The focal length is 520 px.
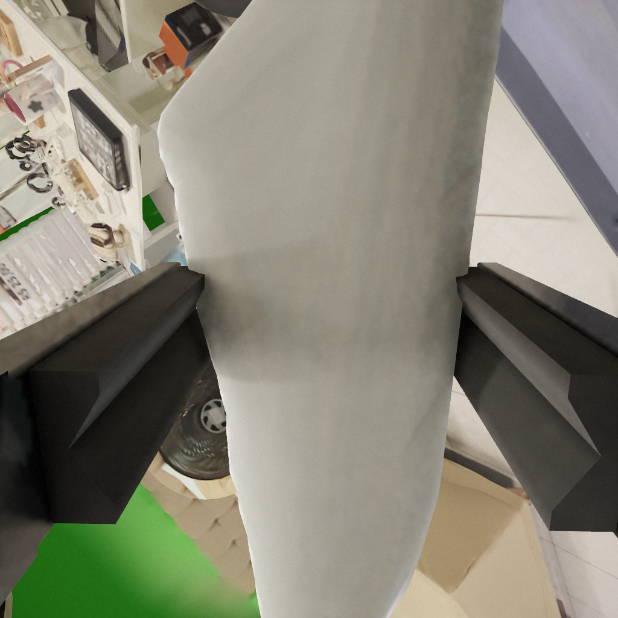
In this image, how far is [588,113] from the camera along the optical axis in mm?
300

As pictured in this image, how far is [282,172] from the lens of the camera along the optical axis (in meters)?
0.103

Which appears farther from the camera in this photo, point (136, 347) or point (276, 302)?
point (276, 302)

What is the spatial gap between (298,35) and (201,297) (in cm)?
5.9

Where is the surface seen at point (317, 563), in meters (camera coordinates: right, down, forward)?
(0.001, 0.042, 0.086)

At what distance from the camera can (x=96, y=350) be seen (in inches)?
2.45

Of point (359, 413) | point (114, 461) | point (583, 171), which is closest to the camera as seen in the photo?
point (114, 461)

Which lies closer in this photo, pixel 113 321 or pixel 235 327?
pixel 113 321

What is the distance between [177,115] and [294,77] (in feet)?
0.090

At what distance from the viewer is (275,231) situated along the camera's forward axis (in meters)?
0.101

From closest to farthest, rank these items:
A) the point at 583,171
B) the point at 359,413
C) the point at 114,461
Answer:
the point at 114,461
the point at 359,413
the point at 583,171

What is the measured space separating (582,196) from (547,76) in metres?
0.071

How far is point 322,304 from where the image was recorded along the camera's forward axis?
94 millimetres

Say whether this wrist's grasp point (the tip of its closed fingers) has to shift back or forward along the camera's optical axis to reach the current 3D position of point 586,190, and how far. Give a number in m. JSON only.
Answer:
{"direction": "forward", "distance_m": 0.164}

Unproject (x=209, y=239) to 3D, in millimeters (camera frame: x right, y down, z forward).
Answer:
(-20, -14, 106)

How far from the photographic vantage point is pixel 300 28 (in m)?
0.110

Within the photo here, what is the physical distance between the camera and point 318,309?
0.094 meters

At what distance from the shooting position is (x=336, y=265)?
3.75 inches

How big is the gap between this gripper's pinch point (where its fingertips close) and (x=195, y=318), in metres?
0.030

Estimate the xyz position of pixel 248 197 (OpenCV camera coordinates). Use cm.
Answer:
(-1.2, -2.2, 10.4)

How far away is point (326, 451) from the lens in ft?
0.293

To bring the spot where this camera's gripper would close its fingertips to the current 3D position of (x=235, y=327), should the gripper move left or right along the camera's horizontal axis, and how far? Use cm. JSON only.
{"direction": "left", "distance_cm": 1.8}

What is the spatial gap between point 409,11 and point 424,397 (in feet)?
0.250

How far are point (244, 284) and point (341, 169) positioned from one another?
0.029 metres

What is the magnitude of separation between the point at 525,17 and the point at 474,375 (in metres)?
0.280

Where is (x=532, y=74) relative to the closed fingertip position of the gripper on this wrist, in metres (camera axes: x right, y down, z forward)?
(0.118, -0.127, 0.165)

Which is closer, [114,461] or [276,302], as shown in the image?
[114,461]
